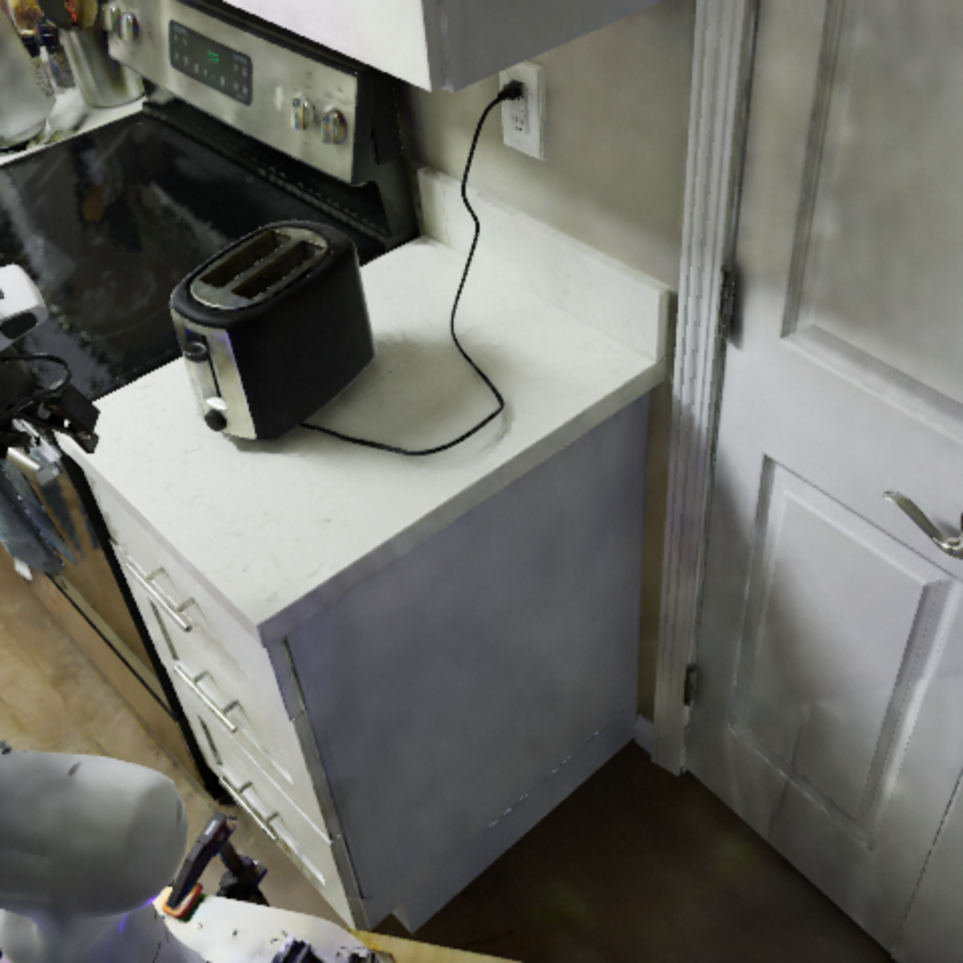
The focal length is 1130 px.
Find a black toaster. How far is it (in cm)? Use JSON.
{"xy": [241, 366], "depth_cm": 132.7}
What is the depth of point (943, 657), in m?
1.373
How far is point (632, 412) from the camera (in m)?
1.582
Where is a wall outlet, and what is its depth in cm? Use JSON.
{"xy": [520, 117], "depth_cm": 148.1}
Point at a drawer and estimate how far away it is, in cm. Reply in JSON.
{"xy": [215, 749], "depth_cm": 191.4}
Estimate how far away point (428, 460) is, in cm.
138.8
